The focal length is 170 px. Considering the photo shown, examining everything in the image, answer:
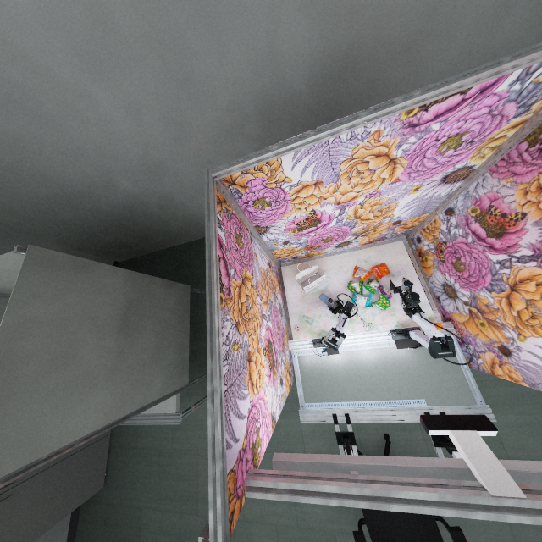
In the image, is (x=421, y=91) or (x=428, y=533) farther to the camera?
(x=428, y=533)

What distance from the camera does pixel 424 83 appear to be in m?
1.364

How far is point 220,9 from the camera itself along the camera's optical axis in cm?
92.9

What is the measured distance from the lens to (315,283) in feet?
4.510

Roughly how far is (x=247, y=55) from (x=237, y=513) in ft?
7.116

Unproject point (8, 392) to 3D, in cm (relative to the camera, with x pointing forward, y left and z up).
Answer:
(76.8, 121.6, -56.2)

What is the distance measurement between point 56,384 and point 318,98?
8.555 ft

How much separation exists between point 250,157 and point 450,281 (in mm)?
1522

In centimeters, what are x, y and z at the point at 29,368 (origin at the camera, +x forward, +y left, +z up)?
(83.5, 121.6, -49.2)

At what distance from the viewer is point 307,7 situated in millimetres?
959

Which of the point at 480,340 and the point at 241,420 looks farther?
the point at 480,340

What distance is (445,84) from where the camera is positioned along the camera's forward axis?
0.470 meters

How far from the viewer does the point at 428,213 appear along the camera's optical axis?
117.7cm

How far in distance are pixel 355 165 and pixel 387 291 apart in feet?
3.389

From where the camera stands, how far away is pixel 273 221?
3.404ft

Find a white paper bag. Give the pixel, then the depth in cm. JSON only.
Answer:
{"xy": [307, 282], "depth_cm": 158.8}

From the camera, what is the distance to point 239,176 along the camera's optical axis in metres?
0.710

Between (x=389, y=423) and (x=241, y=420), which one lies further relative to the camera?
(x=389, y=423)
